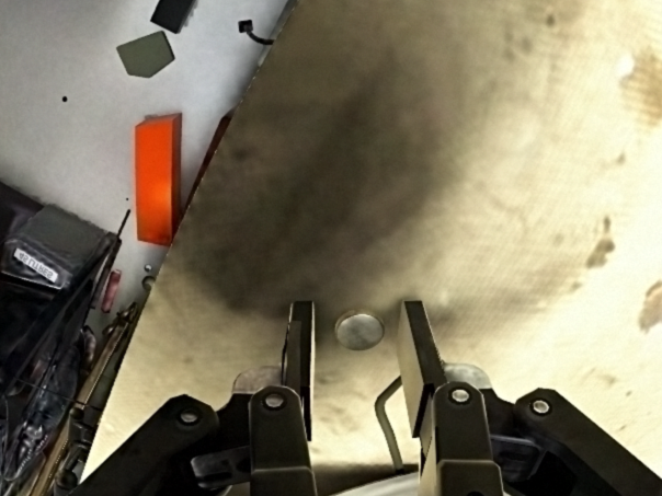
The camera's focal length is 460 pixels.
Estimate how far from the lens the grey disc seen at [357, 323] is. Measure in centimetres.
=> ~13.8 centimetres
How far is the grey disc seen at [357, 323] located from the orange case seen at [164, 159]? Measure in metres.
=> ~0.937 metres
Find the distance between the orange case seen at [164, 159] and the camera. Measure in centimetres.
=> ~96.5 centimetres
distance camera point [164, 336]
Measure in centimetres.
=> ~14.4 centimetres
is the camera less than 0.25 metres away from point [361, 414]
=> yes
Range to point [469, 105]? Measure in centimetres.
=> ~11.0 centimetres
